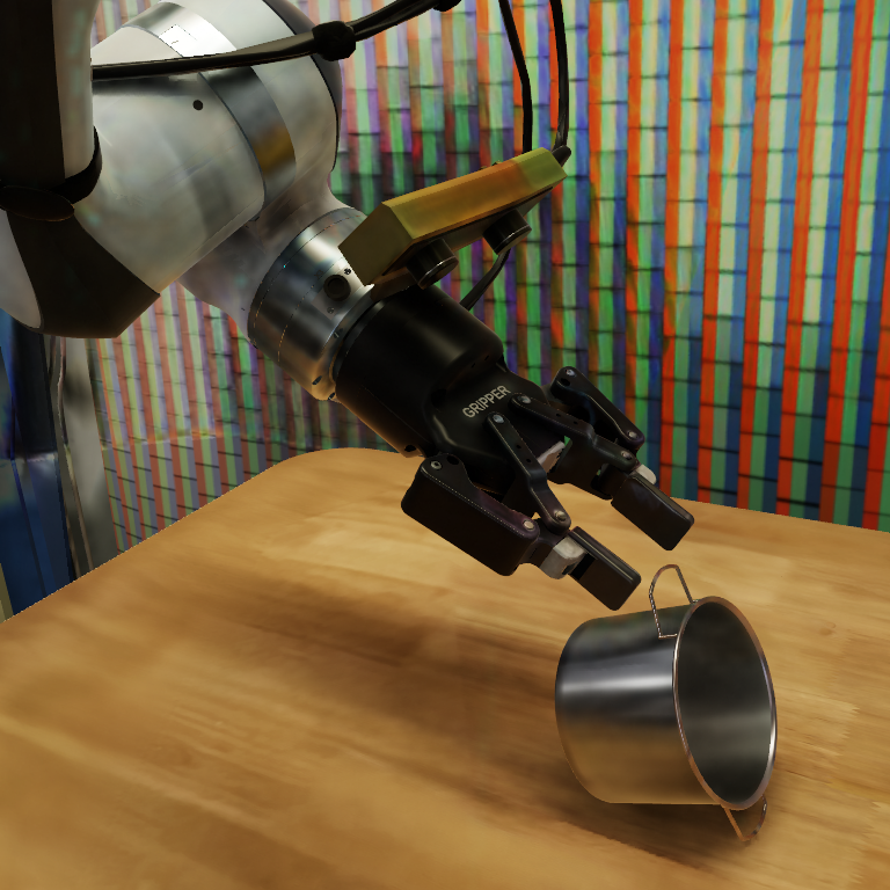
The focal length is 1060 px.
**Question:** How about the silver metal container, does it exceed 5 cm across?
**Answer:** yes

